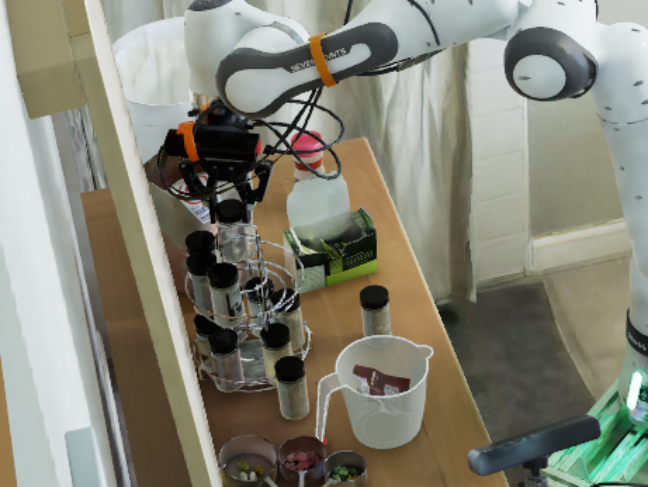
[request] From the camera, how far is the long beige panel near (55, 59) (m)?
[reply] 1.76
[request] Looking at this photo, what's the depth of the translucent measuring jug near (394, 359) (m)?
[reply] 2.91
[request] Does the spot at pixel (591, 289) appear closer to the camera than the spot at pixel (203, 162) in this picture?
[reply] Nope.
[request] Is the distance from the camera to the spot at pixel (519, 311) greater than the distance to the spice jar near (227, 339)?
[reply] Yep.
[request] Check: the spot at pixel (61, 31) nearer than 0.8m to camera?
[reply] Nope.
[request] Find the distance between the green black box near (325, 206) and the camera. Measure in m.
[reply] 3.17
